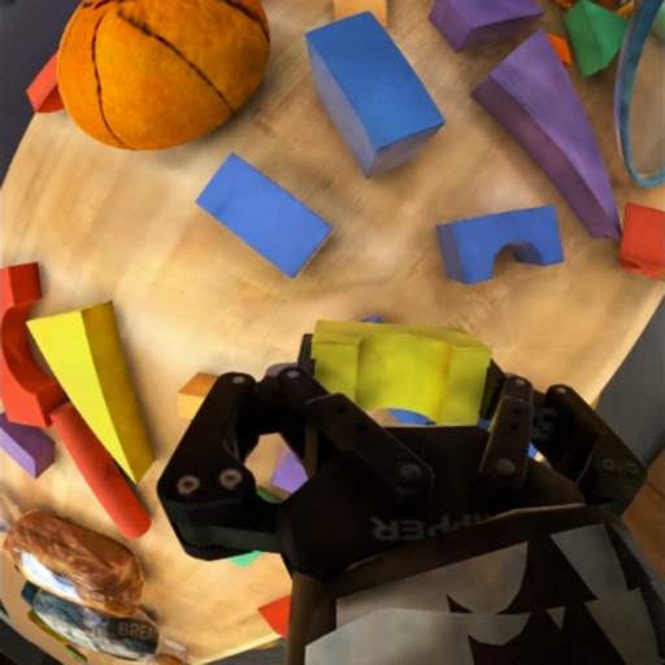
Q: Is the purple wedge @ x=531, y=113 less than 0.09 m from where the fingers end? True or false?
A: false
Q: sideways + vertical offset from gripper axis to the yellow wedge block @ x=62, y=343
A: 0.234 m to the left; 0.012 m down
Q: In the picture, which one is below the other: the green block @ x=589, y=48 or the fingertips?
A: the fingertips
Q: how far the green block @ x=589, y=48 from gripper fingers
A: 0.300 m
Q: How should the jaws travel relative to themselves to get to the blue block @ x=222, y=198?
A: 0.092 m to the left; 0.075 m up; 0.038 m forward
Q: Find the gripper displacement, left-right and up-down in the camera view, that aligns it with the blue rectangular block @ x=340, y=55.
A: 0.025 m to the left; 0.146 m up
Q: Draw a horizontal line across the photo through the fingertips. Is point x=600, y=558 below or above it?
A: below
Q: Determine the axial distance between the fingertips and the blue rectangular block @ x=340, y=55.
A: 0.011 m
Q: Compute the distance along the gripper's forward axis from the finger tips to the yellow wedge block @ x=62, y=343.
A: 0.026 m
